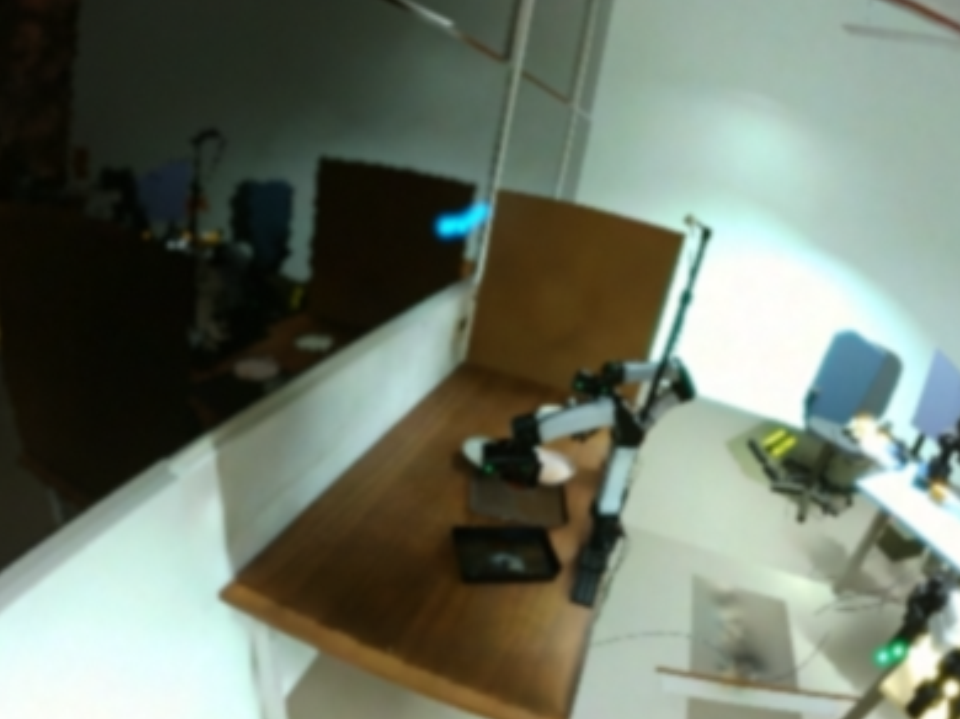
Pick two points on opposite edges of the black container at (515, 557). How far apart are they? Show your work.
Actual size ~ 26.6 cm
Edge pixels: (455, 555), (556, 552)
Size in the image = sqrt((556 - 455)**2 + (555 - 552)**2) = 101 px
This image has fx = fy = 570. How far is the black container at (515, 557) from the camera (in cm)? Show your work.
Depth = focal length * actual size / size in the image = 570 * 26.6 / 101 = 150.1 cm
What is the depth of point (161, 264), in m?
0.805
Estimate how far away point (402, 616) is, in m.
1.231
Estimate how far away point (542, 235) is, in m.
2.242
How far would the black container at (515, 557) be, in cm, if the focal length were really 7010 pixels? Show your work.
Depth = focal length * actual size / size in the image = 7010 * 26.6 / 101 = 1846.2 cm
